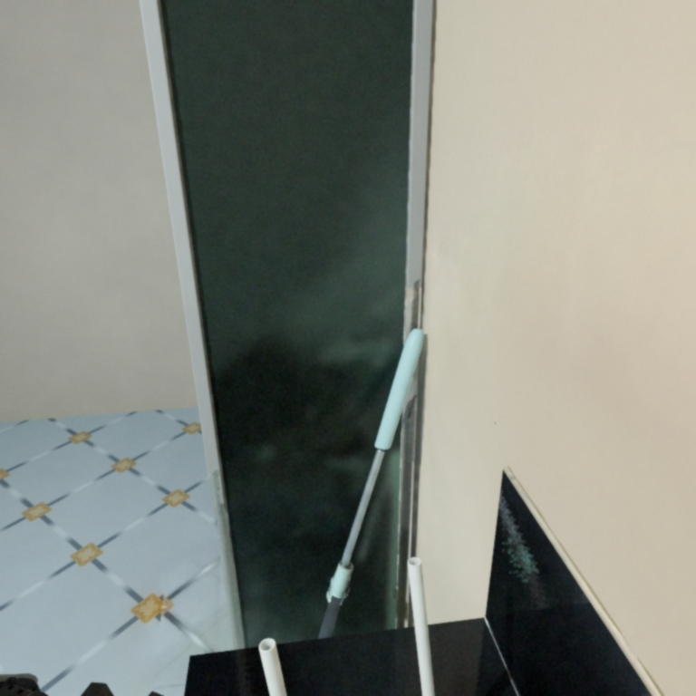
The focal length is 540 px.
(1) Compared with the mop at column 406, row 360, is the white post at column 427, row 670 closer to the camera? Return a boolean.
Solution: true
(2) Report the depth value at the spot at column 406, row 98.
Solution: 98.5 cm
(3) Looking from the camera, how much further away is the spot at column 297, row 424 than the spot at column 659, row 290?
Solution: 76.3 cm
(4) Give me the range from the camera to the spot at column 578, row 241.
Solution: 54.8 cm
